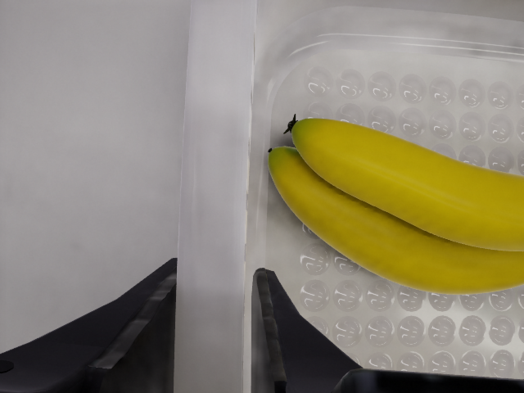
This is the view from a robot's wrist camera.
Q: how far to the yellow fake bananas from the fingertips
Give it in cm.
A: 9.9
